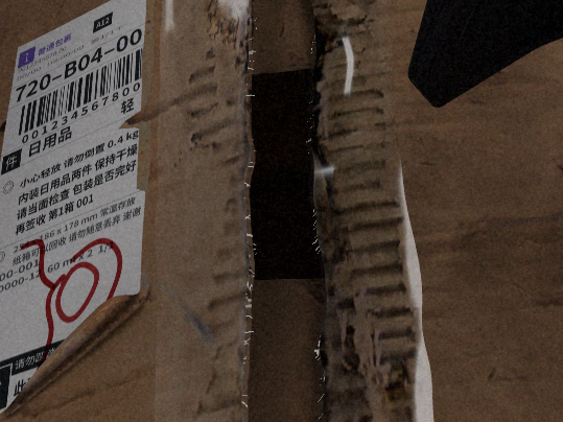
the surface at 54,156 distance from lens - 36.4 centimeters
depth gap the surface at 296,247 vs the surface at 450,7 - 26.2 centimeters
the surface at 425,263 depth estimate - 34.4 centimeters
